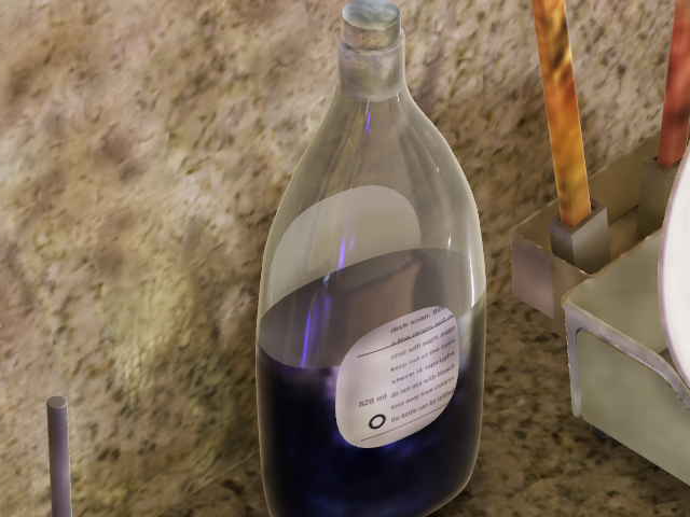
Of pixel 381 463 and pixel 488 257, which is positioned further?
pixel 488 257

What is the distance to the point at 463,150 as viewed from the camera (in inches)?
53.71

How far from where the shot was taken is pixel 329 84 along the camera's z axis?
126.6 cm

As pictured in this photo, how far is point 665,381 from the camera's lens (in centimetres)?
127.8

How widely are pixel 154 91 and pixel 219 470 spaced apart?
0.24m

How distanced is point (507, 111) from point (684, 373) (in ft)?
0.65

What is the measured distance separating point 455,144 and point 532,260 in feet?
0.22

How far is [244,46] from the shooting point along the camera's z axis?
1.21 meters

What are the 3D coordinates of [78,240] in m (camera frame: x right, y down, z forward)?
(-0.113, -0.008, 1.195)

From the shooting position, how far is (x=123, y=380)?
126.2 cm

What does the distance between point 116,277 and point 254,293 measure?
9.5 cm

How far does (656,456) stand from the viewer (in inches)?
51.87

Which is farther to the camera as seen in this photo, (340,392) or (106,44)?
(340,392)

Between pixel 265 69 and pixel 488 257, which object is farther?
pixel 488 257

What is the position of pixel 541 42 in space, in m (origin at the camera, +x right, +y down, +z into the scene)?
(0.087, -0.095, 1.244)

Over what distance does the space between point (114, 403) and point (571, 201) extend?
0.769ft

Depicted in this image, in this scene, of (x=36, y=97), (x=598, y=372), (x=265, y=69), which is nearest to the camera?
(x=36, y=97)

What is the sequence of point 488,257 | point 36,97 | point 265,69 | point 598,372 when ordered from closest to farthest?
1. point 36,97
2. point 265,69
3. point 598,372
4. point 488,257

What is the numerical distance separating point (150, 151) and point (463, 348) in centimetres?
17.4

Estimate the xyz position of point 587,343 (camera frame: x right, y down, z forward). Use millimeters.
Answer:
(112, 39, 1307)

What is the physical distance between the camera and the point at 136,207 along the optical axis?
1.21 metres

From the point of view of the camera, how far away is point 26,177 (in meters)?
1.15

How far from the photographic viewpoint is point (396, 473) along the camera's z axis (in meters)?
1.28
